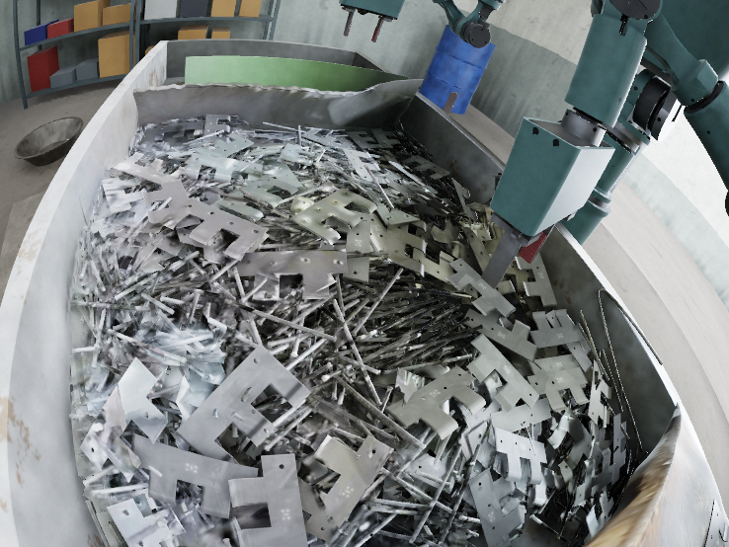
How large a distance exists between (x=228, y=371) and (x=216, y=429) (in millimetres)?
45

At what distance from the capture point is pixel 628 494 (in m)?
0.124

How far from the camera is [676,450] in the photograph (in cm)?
12.9

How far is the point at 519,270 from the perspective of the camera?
1.399 ft

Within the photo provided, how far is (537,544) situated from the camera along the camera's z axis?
0.222 meters

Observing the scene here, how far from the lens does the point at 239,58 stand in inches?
19.40

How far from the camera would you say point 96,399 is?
0.176m

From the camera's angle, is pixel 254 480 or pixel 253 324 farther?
pixel 253 324

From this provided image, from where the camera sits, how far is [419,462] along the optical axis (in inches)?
9.27

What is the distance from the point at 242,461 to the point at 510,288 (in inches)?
14.61

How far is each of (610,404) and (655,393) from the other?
7.6 centimetres

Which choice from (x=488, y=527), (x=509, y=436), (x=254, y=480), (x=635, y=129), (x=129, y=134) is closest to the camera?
(x=254, y=480)

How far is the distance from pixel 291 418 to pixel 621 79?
1.172 feet

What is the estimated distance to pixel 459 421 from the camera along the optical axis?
11.36 inches

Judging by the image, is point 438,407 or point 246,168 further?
point 246,168

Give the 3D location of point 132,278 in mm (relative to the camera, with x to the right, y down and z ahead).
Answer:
(-217, 6, 245)

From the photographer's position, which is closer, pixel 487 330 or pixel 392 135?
pixel 487 330

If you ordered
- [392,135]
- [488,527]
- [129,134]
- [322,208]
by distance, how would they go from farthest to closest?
[392,135] > [129,134] > [322,208] > [488,527]

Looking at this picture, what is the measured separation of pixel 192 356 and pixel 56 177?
26.2cm

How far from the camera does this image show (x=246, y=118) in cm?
59.8

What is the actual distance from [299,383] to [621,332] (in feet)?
1.343

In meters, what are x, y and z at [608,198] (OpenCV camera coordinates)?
(0.478, -0.145, 0.485)

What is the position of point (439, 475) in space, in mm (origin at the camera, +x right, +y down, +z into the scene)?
(63, 173, 230)
